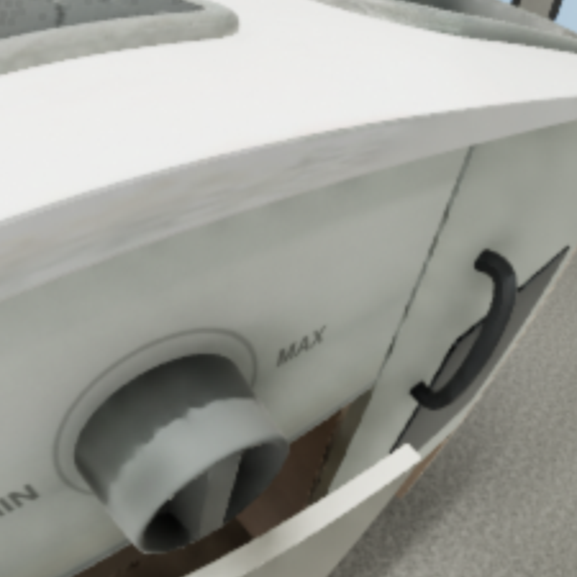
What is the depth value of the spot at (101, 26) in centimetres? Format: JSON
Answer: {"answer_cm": 7.1}
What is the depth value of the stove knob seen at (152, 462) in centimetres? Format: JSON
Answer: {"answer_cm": 6.8}
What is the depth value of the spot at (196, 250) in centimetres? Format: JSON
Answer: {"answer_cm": 6.7}
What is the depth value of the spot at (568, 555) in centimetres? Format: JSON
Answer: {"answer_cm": 61.9}
